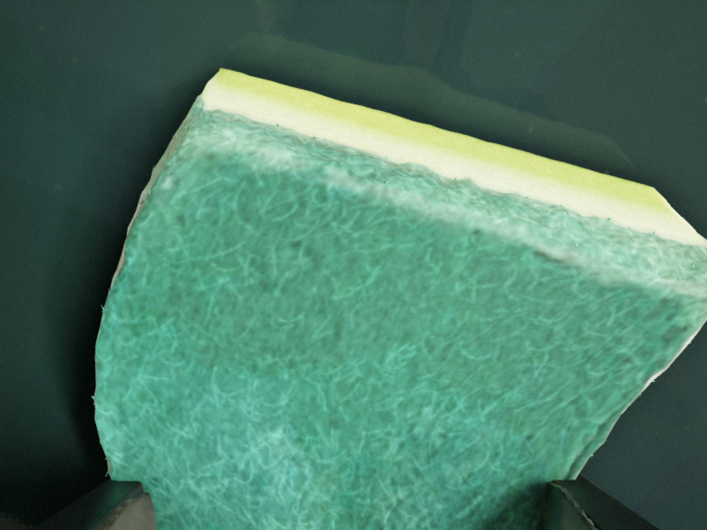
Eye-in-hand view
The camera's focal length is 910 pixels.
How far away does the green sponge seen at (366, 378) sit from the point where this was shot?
111 millimeters
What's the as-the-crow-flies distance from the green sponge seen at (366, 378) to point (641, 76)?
59 millimeters
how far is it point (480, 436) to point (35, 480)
85 millimeters
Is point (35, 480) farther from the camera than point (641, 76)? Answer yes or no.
Yes
